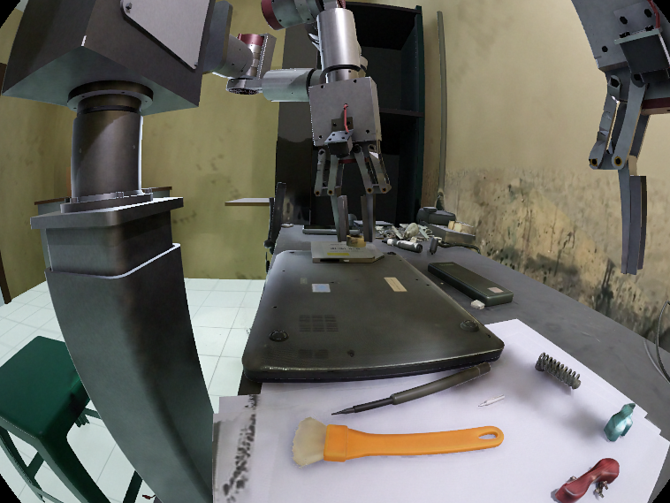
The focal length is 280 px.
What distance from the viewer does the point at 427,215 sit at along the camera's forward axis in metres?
0.875

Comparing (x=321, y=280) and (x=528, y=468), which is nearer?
(x=528, y=468)

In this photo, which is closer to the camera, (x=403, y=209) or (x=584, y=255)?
(x=584, y=255)

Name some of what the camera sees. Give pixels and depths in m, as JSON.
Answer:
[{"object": "orange handled brush", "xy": [308, 444], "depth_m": 0.135}, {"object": "dark grey spring", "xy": [567, 379], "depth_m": 0.160}, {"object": "black power bank", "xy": [445, 273], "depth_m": 0.435}, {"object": "silver optical drive", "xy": [369, 252], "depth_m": 0.478}]

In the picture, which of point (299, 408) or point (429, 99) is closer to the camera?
point (299, 408)

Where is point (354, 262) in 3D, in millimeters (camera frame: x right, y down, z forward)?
(32, 18, 442)

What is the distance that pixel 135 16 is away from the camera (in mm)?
156

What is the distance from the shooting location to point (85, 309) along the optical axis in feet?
0.738

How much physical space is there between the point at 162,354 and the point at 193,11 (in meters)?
0.484

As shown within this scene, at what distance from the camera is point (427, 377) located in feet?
0.681

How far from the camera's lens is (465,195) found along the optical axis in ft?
2.647

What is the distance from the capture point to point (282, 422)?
159mm

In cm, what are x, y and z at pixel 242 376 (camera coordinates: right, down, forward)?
(-7.6, 10.2, 20.4)

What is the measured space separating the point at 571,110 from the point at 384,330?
0.561 metres

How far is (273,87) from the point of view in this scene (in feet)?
1.829

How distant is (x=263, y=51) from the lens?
0.558m

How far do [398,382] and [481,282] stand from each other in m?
0.264

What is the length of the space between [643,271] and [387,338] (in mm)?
439
